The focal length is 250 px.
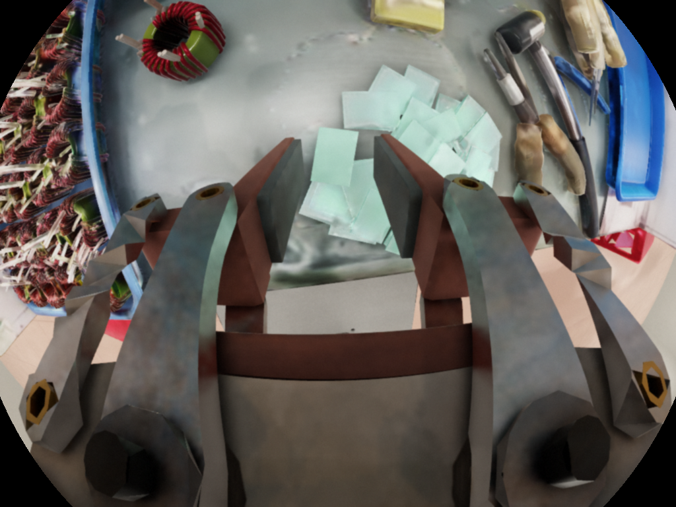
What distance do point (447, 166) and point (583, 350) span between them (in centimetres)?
14.5

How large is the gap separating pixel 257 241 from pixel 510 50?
211 millimetres

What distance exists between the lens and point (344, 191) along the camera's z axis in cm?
15.2

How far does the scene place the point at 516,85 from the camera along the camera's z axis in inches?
4.65

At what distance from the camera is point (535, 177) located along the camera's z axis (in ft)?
0.473

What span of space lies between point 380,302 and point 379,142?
61.4cm

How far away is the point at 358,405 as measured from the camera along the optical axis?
0.060 feet

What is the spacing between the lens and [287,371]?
0.071ft

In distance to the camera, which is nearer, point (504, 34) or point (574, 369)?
point (574, 369)

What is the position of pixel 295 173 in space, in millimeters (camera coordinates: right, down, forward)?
(-15, -29, 86)

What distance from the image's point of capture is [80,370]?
16mm

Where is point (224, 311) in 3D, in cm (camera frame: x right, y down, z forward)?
(-30.9, 15.7, 62.8)

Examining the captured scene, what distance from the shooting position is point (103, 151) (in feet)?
0.369

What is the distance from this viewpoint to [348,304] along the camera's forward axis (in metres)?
0.660

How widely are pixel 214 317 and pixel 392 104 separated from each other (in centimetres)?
15.2

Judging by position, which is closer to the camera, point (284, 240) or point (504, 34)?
point (284, 240)

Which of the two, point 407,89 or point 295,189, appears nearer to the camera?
point 295,189

